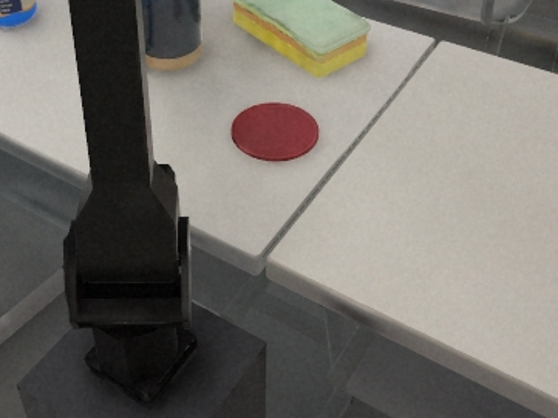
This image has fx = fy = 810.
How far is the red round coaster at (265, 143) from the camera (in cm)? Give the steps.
Actual size ~ 9.0 cm
Edges: (230, 131), (318, 131)
Size in pixels = 318 - 230 = 88 px
Depth = focal length * actual size / size in pixels = 810 * 9.0 / 88 = 82.8 cm
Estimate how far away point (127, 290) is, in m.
0.590
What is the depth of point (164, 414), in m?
0.602
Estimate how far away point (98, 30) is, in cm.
47.4
